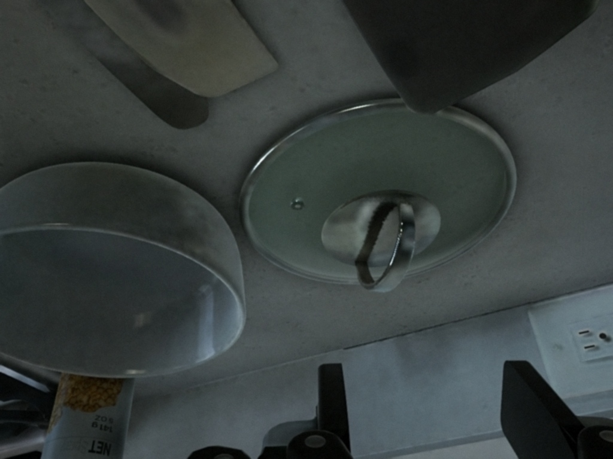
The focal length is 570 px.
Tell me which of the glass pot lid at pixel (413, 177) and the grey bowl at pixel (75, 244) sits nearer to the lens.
the glass pot lid
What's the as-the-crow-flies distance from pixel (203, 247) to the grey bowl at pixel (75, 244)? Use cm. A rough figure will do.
~13 centimeters
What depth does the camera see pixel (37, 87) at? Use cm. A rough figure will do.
~30 centimeters
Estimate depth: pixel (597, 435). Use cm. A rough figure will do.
~12 centimeters
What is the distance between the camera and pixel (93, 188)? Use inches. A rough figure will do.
~12 inches
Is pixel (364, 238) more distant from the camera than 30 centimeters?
yep
